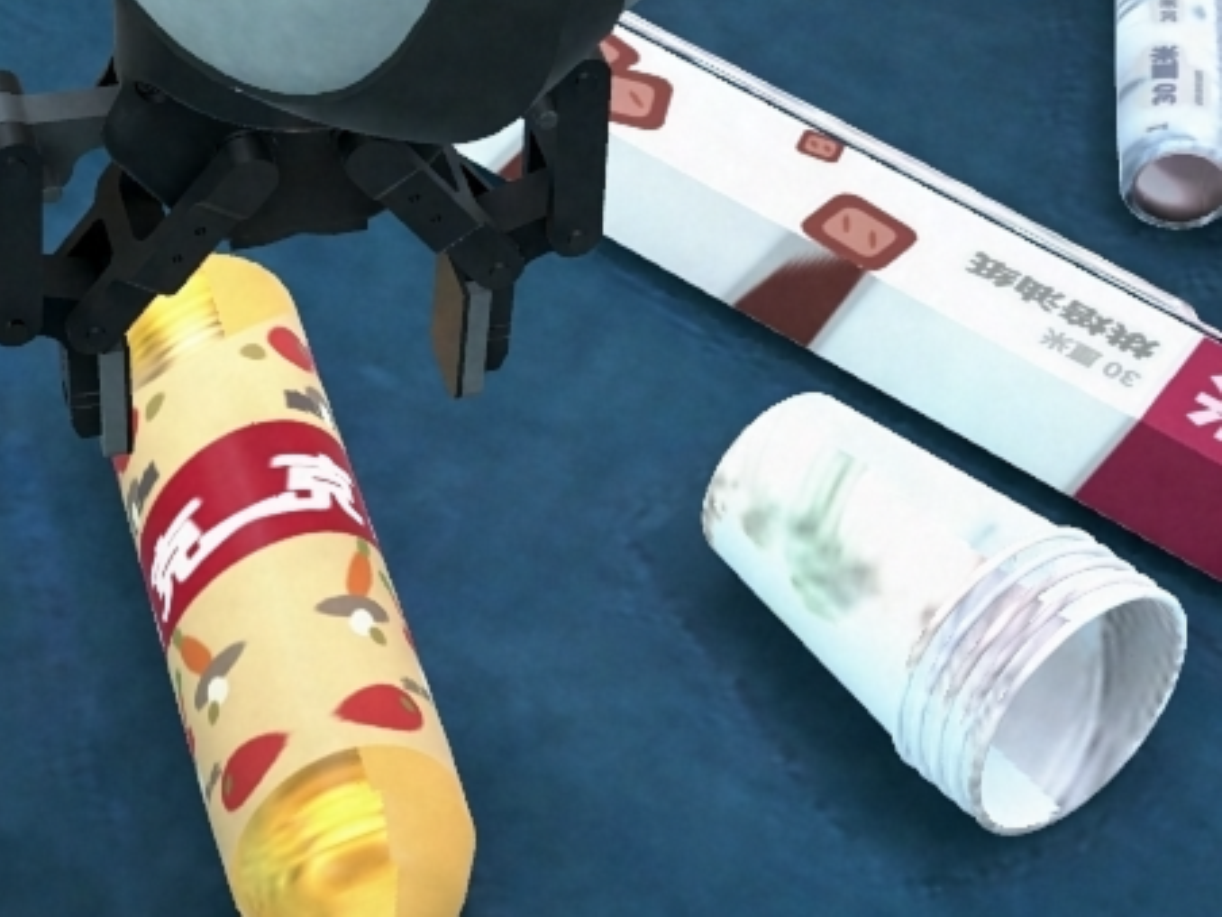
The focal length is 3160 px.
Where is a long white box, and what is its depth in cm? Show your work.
Location: (804, 236)
Edges: (871, 383), (968, 211)
Size in the image = √((968 - 871)² + (383 - 211)²) = 197 px
Real size ≈ 5.6 cm
Depth = focal length × real size / size in the image = 3160 × 5.6 / 197 = 89.8 cm
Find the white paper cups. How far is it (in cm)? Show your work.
Location: (971, 645)
Edges: (729, 449), (1132, 751)
Size in the image = √((1132 - 729)² + (751 - 449)²) = 504 px
Real size ≈ 12.8 cm
Depth = focal length × real size / size in the image = 3160 × 12.8 / 504 = 80.3 cm
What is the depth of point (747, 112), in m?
0.924
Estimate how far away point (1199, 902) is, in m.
0.788
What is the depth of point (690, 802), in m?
0.802
